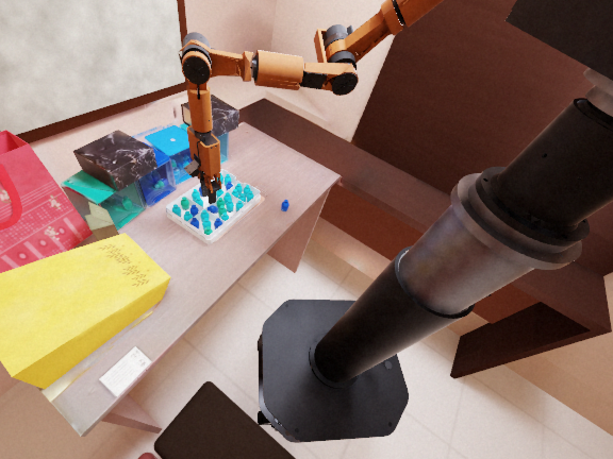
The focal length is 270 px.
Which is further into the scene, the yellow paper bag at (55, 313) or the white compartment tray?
white compartment tray
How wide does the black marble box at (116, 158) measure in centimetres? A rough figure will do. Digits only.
16
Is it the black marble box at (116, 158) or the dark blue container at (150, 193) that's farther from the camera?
dark blue container
